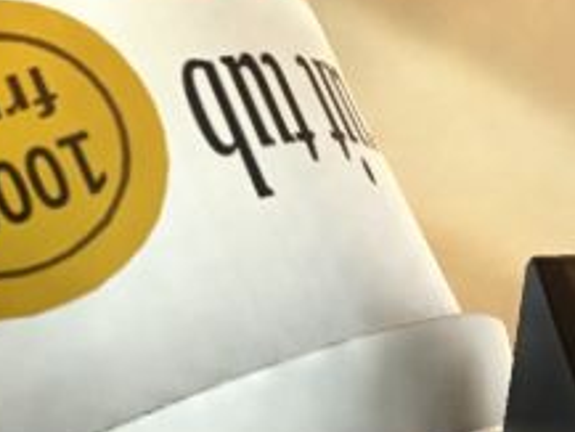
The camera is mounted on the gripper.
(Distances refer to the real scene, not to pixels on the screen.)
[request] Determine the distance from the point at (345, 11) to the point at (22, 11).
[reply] I'd say 100 mm.
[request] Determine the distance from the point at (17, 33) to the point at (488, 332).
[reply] I'd say 48 mm.
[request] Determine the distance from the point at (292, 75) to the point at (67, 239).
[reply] I'd say 29 mm.
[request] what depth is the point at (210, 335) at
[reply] Maybe 123 mm.
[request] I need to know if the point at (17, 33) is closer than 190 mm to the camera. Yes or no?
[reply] yes
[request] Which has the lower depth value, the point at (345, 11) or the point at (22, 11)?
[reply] Should be the point at (22, 11).
